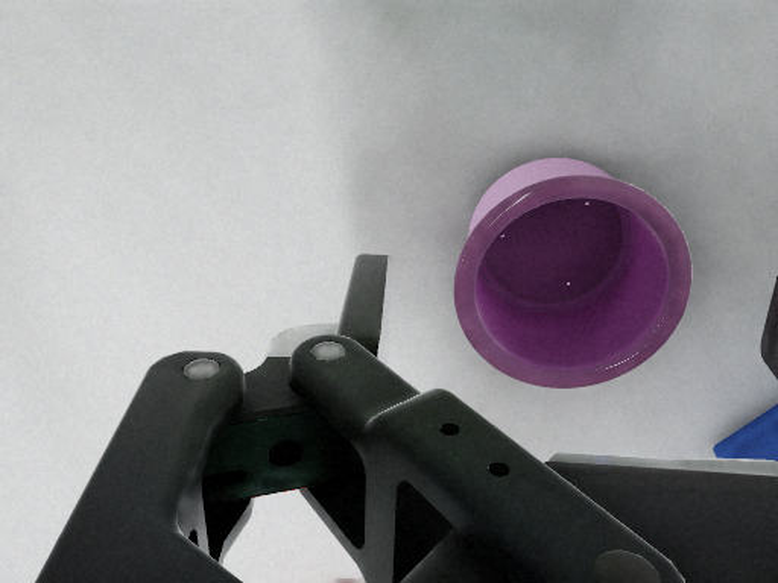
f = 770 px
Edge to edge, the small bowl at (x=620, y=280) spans 6cm.
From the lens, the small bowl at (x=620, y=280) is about 22cm away.
